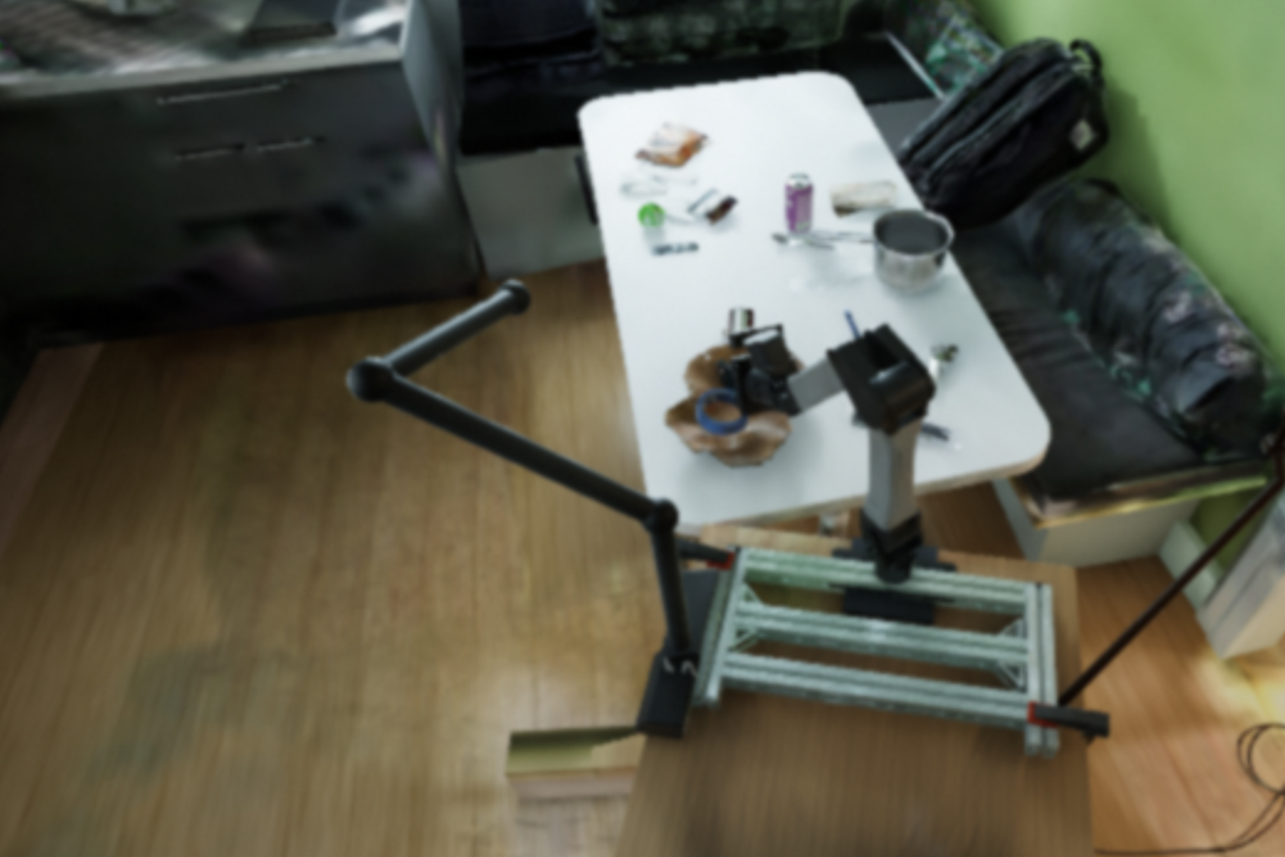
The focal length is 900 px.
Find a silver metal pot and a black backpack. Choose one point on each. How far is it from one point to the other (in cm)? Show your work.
Silver metal pot: pixel (909, 263), depth: about 187.6 cm
Black backpack: pixel (976, 157), depth: about 226.2 cm
Difference across the image: about 40.7 cm
Depth difference = 226.2 - 187.6 = 38.6 cm
Straight-line distance = sqrt(difference across the image^2 + depth difference^2) = sqrt(40.7^2 + 38.6^2) = 56.1 cm
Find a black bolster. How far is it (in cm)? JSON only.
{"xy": [1194, 380], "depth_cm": 180.3}
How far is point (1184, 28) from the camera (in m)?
2.00
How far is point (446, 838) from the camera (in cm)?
189.0
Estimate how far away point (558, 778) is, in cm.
186.9
